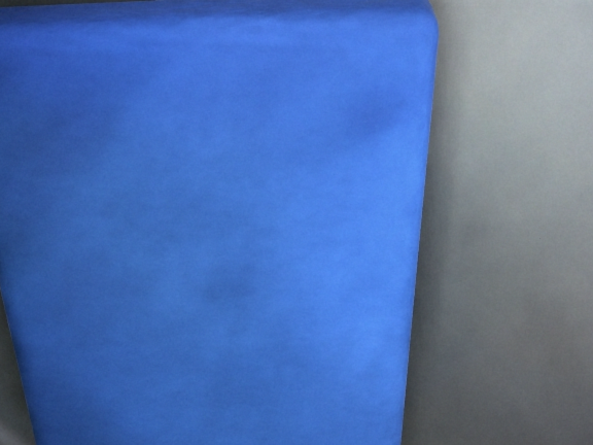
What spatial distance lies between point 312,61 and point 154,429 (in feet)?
0.248

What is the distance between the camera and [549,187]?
0.438ft

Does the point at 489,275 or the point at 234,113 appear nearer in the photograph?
the point at 234,113

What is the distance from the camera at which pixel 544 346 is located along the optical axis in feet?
0.494

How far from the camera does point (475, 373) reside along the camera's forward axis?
0.155m

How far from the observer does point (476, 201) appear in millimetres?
136

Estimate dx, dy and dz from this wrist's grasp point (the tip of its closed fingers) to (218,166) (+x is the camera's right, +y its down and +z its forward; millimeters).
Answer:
(-7, -23, 27)

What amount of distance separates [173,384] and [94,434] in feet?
0.066

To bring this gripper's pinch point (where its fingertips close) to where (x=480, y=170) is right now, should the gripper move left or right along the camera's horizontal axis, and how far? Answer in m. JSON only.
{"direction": "right", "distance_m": 0.036}

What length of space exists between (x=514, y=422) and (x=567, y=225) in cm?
4.8

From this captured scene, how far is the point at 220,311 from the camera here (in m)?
0.129

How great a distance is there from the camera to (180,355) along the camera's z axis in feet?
0.441

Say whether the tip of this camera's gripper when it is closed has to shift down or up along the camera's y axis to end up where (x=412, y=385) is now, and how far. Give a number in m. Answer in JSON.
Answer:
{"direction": "down", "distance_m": 0.019}

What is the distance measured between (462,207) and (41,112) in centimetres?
7.1

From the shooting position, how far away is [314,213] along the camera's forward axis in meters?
0.119

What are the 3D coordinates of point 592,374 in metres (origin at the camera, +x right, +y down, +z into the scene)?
(0.059, 0.030, 0.153)

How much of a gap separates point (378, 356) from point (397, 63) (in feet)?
0.170

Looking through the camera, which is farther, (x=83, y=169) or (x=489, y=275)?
(x=489, y=275)

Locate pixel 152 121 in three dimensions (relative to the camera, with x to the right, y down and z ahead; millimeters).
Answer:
(-21, -15, 113)

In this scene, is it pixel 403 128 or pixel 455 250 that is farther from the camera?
pixel 455 250

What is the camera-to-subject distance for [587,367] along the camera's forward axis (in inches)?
6.01

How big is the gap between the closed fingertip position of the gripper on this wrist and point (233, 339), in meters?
0.043

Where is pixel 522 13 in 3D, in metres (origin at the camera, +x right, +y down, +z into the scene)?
(0.035, -0.032, 0.119)

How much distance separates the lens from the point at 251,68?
10.8 cm

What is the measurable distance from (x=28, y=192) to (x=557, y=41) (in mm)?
85
